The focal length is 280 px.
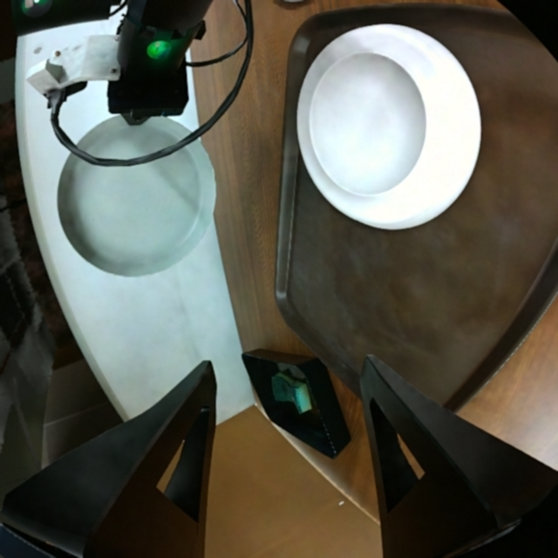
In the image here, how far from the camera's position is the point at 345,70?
179mm

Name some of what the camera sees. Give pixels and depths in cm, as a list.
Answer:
- white plate [378,125]: 17.9 cm
- green sponge [288,385]: 49.2 cm

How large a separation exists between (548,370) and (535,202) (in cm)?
12.6

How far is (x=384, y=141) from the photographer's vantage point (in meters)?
0.181

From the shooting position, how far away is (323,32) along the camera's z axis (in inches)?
7.74

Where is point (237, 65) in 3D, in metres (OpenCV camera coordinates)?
(-0.062, -0.321, 0.332)

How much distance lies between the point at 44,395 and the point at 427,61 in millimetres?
870

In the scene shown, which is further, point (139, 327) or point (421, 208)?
point (139, 327)

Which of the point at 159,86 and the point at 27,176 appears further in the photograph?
the point at 27,176

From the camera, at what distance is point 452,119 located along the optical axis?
0.132 meters

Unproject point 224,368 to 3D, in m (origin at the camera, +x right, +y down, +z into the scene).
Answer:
(-0.146, 0.240, 0.714)

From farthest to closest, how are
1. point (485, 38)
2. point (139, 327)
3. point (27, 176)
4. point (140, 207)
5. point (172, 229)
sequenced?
point (139, 327) > point (27, 176) > point (172, 229) > point (140, 207) > point (485, 38)

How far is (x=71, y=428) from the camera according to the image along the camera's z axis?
1.716ft

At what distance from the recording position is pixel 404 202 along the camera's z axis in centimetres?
18.8

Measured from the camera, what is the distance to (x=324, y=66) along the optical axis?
0.193 m

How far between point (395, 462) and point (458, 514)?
0.044 m

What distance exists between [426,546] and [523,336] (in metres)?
0.170

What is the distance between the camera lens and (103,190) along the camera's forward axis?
256 millimetres
